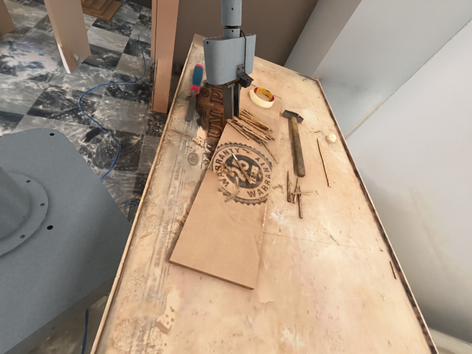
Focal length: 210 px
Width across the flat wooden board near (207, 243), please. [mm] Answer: About 157 millimetres
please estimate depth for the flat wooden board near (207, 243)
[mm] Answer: About 380 millimetres
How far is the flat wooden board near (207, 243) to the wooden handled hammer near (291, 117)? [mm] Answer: About 563 millimetres
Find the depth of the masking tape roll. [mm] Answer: About 747 millimetres
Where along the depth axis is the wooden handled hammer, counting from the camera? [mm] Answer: About 750 millimetres
